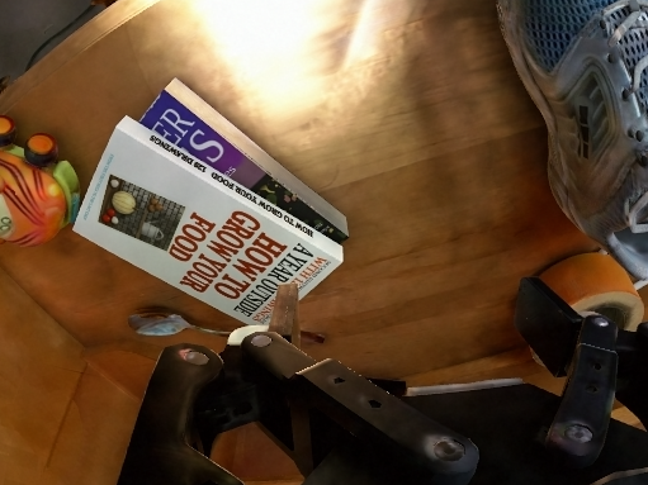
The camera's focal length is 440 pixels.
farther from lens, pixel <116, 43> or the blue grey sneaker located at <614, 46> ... Pixel <116, 43>.
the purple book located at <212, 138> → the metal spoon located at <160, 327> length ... 25.8cm.
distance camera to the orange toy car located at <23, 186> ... 26.8cm.
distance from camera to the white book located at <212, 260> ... 30.9cm.
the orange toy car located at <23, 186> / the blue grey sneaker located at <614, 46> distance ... 37.9cm.
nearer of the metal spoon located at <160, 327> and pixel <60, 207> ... Pixel <60, 207>.
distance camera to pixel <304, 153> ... 30.2cm.
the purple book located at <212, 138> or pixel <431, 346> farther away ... Pixel <431, 346>.
